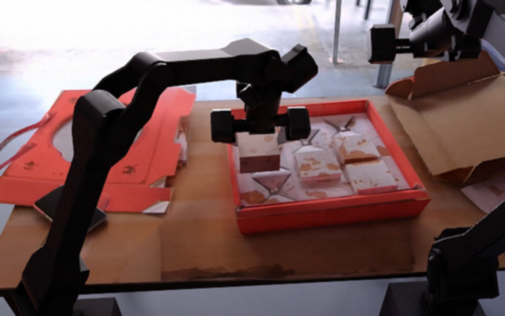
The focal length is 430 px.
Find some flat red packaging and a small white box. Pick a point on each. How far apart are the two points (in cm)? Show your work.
Flat red packaging: pixel (21, 130), depth ≈ 108.6 cm
Small white box: pixel (323, 165), depth ≈ 91.3 cm
Difference in the image plane ≈ 74.6 cm
Depth difference = 108.6 - 91.3 = 17.3 cm
Distance = √(difference in the image plane² + depth difference²) = √(74.6² + 17.3²) = 76.6 cm
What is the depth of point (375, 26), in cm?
69.8
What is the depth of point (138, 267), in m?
0.784
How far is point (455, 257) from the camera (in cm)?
59.6
